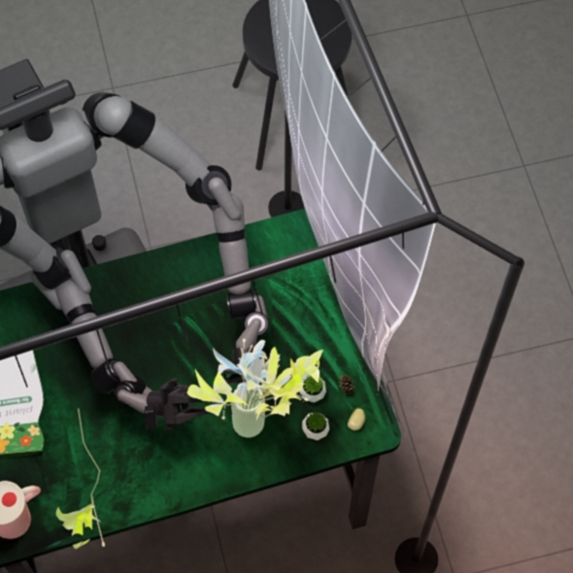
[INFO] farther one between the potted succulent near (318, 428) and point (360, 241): the potted succulent near (318, 428)
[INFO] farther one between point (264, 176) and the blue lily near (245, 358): point (264, 176)
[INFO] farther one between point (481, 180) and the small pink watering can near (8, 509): point (481, 180)
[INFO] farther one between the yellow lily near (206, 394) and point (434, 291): point (434, 291)
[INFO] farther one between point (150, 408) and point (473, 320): point (473, 320)
